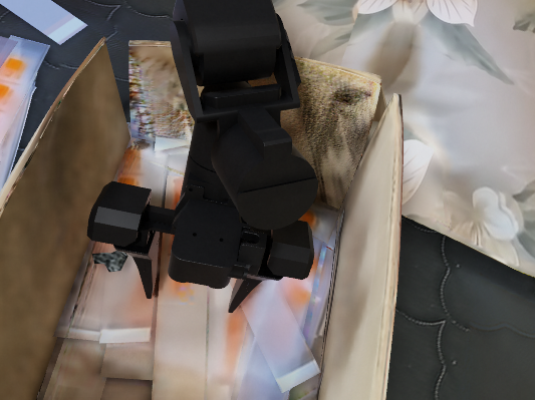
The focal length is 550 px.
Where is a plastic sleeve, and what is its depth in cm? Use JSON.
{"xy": [9, 75], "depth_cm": 60.7}
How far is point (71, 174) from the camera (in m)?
0.459
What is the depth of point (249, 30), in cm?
36.9
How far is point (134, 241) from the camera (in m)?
0.441
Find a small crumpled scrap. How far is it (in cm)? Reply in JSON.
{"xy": [119, 260], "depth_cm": 52.4}
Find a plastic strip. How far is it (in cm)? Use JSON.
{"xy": [66, 24], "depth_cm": 66.4}
